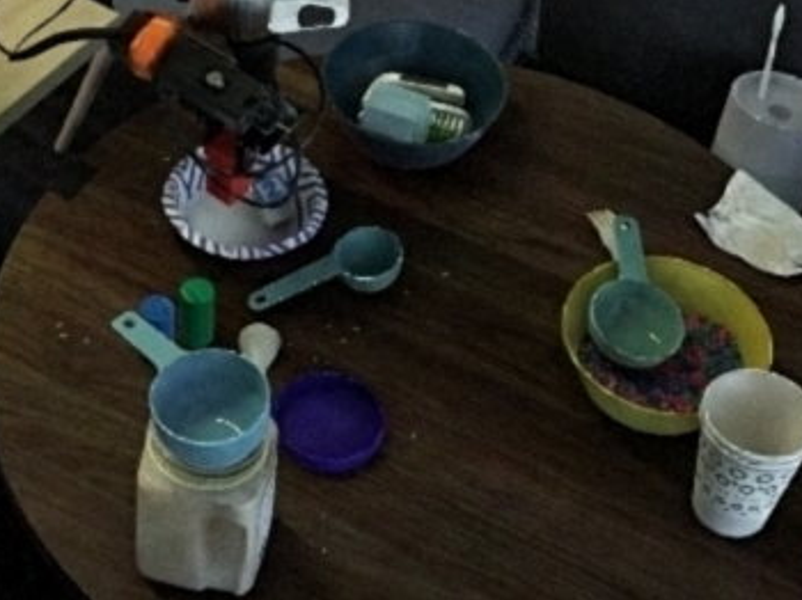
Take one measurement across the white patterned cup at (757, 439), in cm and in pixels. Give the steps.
Real size: about 13.8 cm
Opposite edges: (750, 535), (763, 371)
Size in the image = sqrt((763 - 750)^2 + (535 - 371)^2) = 165 px
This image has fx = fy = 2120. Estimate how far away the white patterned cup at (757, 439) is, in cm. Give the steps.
Depth = focal length * real size / size in the image = 2120 * 13.8 / 165 = 177.3 cm
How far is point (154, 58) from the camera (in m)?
1.712
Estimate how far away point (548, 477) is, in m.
1.757
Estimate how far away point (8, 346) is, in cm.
186.2
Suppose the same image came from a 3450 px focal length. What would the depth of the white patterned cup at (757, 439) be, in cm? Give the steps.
Depth = focal length * real size / size in the image = 3450 * 13.8 / 165 = 288.5 cm
